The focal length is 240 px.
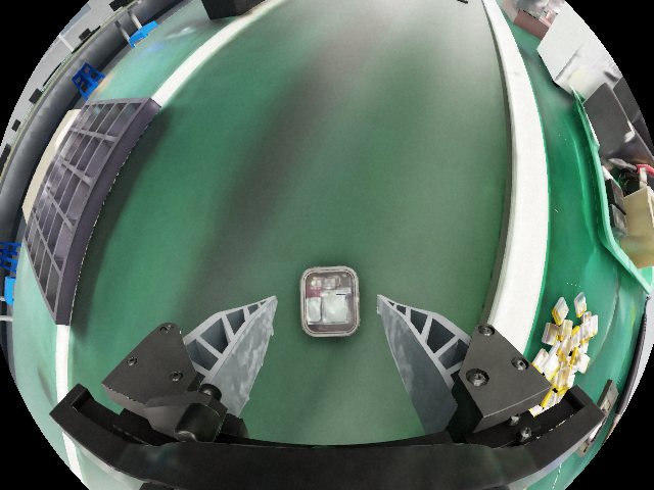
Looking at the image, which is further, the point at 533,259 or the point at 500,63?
the point at 500,63

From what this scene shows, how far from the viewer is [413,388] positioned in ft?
0.21

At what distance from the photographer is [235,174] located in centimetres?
17.3

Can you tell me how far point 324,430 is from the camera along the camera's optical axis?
0.422 feet

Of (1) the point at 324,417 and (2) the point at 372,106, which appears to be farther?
(2) the point at 372,106

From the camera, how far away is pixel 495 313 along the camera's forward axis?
5.05 inches

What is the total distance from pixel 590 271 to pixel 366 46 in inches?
13.58

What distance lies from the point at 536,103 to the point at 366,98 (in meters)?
0.23

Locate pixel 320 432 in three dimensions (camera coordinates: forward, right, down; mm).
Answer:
(128, -5, 131)

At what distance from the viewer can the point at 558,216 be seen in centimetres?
13.9

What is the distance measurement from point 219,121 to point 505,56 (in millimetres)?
392

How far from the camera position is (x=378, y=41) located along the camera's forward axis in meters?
0.21

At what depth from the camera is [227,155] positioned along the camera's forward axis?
0.581ft

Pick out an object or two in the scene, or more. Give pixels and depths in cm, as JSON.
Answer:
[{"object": "dark tray", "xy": [98, 166], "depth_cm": 18.3}, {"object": "case", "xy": [321, 299], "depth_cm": 14.3}]

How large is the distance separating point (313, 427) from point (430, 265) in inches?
5.51

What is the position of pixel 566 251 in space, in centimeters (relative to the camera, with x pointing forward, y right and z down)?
(13.2, 21.5, 0.6)

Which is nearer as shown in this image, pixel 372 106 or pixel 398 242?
pixel 398 242

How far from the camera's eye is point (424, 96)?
0.597 feet
